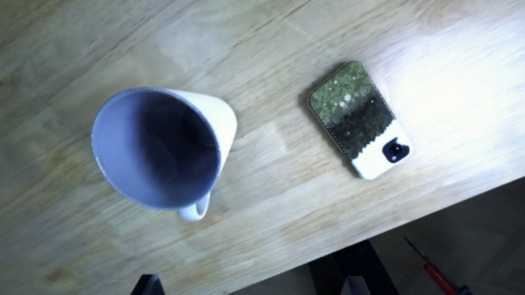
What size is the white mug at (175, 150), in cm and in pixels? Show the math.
Actual span ~ 8.4 cm
Endpoints: (92, 123), (222, 166)
Apparent span = sqrt((222 - 92)**2 + (166 - 123)**2) = 137 px
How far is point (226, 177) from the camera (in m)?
0.261
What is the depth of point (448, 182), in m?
0.262
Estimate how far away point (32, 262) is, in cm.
30.8
